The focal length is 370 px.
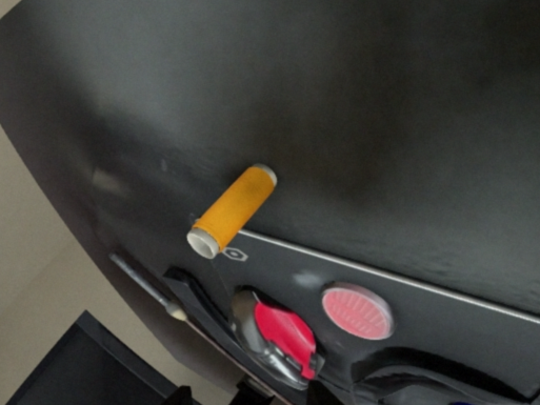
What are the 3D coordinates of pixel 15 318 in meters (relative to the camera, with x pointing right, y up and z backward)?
(-1.025, -0.447, -1.181)

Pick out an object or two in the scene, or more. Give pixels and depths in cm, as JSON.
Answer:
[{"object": "wand", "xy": [172, 307], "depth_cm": 43.8}, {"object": "pink disc", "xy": [344, 303], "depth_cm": 22.3}, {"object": "orange thread spool", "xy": [259, 184], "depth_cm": 19.0}]

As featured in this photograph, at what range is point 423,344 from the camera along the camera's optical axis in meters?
0.215

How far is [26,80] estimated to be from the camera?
29.7 cm

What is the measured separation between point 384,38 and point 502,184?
0.236 ft

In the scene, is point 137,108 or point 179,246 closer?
point 137,108

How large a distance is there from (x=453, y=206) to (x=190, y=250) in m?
0.246

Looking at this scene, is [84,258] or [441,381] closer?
[441,381]

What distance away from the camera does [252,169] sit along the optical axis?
0.195 m

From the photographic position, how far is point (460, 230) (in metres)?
0.152

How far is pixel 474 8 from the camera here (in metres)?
0.093

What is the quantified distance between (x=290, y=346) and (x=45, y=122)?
33.0cm

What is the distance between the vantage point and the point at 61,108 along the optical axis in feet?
0.960

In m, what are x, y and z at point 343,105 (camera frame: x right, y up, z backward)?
(0.030, 0.040, -0.147)

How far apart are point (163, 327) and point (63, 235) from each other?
3.475ft

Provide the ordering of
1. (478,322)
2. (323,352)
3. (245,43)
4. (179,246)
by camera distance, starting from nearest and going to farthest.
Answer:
(245,43)
(478,322)
(323,352)
(179,246)

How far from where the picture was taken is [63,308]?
1168 millimetres

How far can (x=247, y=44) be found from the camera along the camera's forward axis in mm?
152
